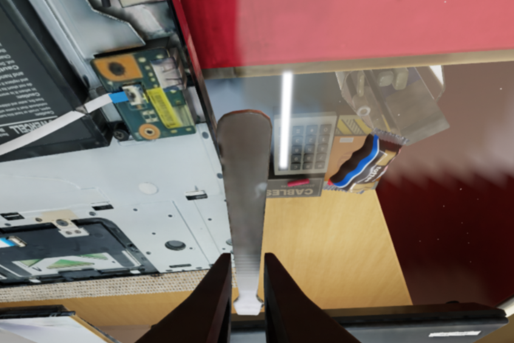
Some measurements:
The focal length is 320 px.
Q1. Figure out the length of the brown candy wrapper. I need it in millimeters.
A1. around 38 millimeters

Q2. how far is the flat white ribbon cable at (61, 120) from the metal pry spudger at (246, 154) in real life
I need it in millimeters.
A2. 91 millimeters

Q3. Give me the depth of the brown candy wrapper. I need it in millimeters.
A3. It's about 151 millimeters away.

